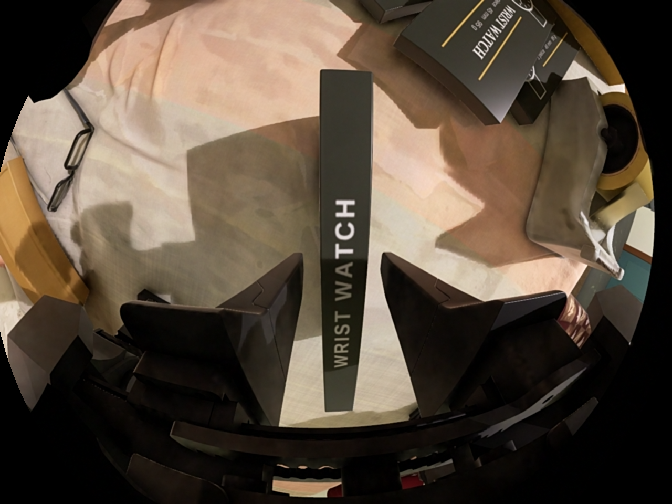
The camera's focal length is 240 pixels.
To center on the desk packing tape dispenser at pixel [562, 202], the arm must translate right.
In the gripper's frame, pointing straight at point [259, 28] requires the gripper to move up.
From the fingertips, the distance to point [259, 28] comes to 20cm.
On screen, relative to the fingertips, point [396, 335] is lower.
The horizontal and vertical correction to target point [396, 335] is 7cm right and 14cm down.
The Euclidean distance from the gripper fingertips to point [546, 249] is 26cm.
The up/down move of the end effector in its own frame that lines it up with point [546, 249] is 4cm down.
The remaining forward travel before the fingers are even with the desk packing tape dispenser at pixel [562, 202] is 5cm.
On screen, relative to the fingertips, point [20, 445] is lower.
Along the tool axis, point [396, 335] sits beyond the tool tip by 8cm.
